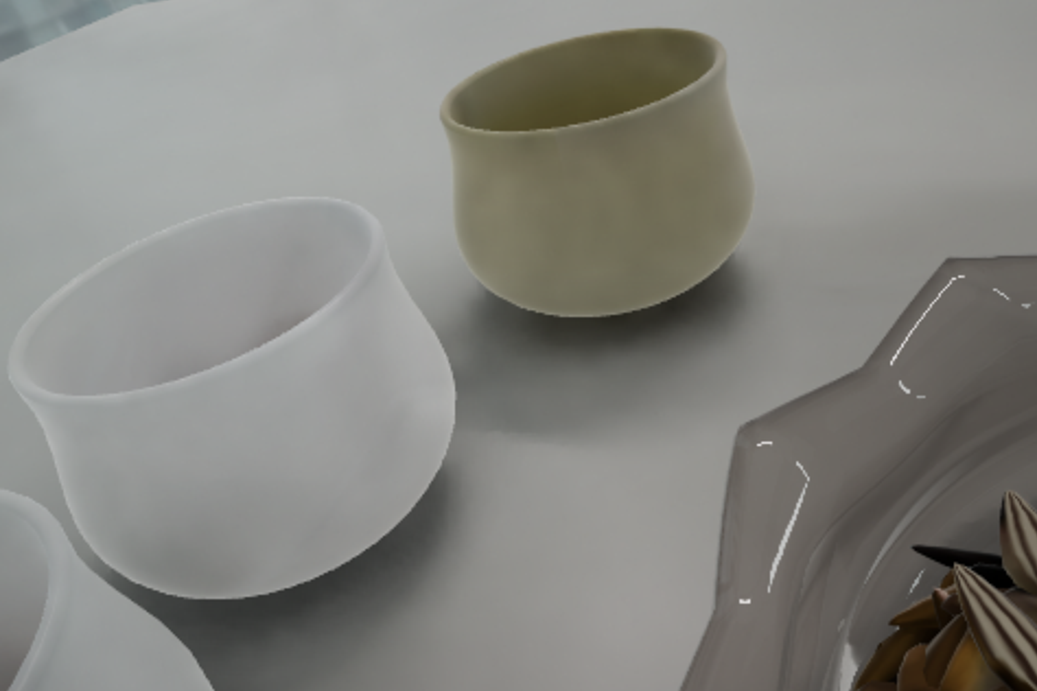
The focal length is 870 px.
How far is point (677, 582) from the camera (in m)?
0.148
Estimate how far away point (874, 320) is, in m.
0.195
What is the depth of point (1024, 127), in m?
0.254
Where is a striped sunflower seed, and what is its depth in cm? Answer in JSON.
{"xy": [1029, 672], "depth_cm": 8.5}
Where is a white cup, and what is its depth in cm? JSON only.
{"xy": [213, 385], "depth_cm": 13.0}
